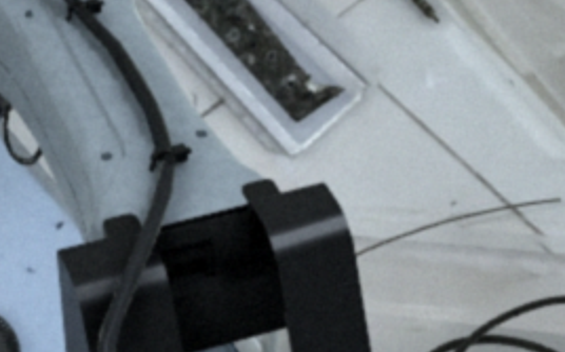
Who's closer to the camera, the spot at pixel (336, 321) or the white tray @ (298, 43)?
Should be the spot at pixel (336, 321).
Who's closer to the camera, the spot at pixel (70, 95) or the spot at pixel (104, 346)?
Should be the spot at pixel (104, 346).
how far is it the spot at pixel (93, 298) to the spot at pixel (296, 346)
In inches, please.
I get 2.7 inches.
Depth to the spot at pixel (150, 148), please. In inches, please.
It's roughly 25.7 inches from the lens.
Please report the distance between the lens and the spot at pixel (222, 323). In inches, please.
Somewhere near 25.3 inches.
